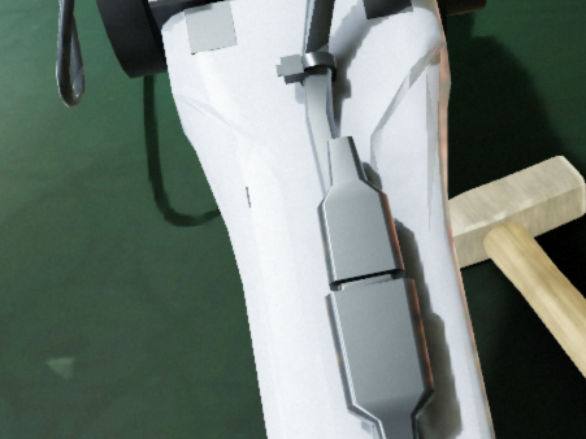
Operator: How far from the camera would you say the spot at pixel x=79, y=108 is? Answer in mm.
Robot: 744 mm
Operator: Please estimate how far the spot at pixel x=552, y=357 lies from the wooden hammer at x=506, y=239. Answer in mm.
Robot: 59 mm
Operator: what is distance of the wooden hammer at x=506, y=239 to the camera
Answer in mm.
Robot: 583 mm
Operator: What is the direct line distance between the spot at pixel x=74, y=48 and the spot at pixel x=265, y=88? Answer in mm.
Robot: 377 mm
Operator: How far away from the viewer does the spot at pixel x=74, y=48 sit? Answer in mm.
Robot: 657 mm
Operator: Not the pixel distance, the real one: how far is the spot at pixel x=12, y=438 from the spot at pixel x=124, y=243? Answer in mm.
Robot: 120 mm
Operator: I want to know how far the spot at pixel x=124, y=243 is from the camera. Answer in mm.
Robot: 655 mm
